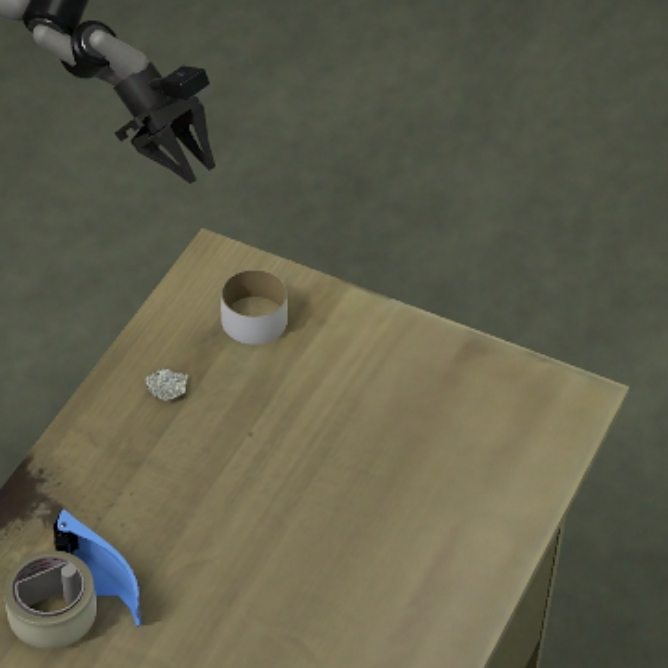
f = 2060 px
Prompt: How wide should I open the fingers to get around the white cardboard tape core, in cm? Answer in JSON.
Response: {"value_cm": 8}

